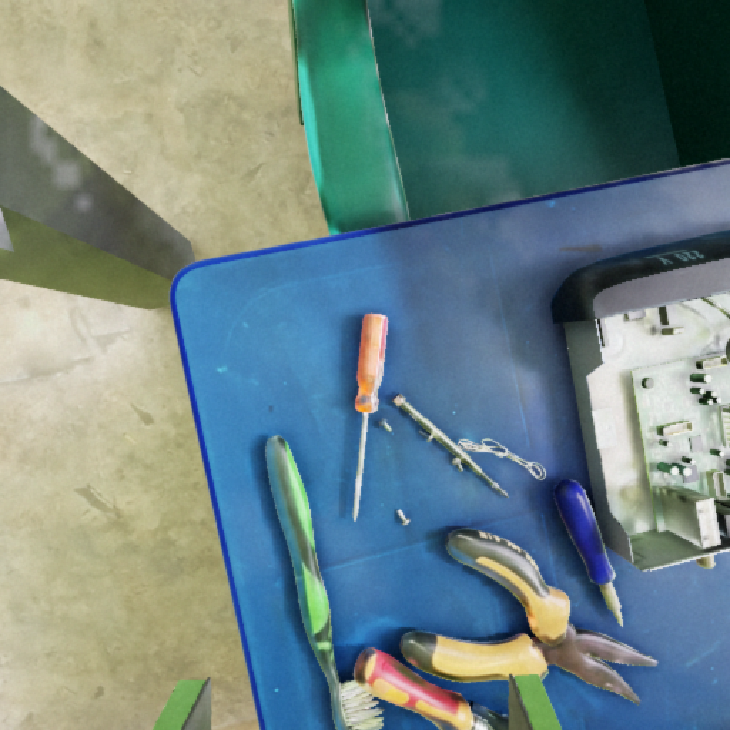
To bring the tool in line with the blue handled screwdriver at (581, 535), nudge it right.
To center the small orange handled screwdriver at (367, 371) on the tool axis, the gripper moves 0.3 cm to the right and 10.0 cm up.
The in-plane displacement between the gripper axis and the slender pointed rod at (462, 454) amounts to 6.3 cm to the right and 4.9 cm up.
